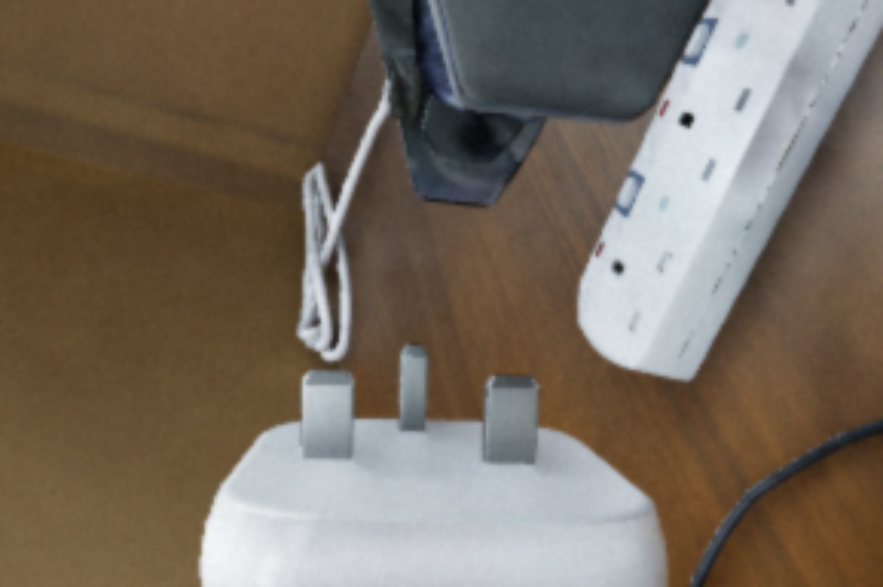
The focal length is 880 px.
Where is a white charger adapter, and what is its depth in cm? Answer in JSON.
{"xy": [337, 530], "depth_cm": 8.2}
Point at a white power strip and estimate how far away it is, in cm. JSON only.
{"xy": [685, 233], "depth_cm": 28.6}
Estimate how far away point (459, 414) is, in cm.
47.0
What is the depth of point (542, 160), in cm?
43.0
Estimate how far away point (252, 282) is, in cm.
71.0
